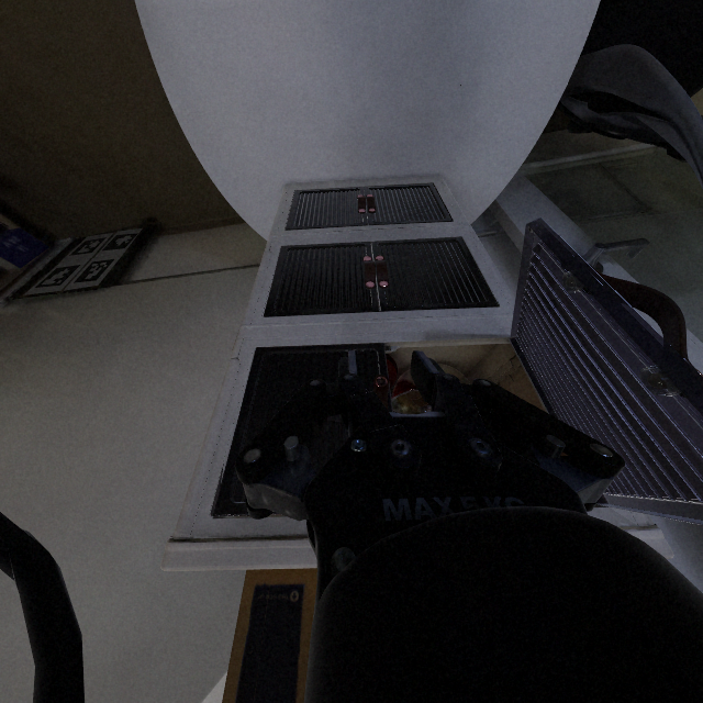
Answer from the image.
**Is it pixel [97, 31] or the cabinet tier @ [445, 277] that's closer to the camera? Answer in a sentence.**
Weighing pixel [97, 31] against the cabinet tier @ [445, 277] for camera distance, the nearer is the cabinet tier @ [445, 277].

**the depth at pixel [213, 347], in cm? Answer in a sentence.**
From the viewpoint of this photo, pixel [213, 347] is 80.8 cm away.

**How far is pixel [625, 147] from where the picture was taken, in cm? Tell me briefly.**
Pixel [625, 147] is at a depth of 90.3 cm.

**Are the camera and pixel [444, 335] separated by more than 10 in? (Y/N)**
Y

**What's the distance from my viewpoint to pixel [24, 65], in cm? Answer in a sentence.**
Seen from the camera, pixel [24, 65] lies at a depth of 86.8 cm.

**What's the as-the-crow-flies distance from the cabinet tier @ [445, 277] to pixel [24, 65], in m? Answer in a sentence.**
Taking depth into account, the cabinet tier @ [445, 277] and pixel [24, 65] are 1.886 m apart.

